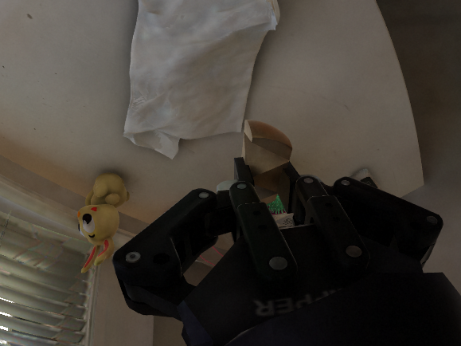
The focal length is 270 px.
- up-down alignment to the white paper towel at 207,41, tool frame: 0.080 m up
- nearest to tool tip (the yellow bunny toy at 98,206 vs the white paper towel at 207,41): the white paper towel
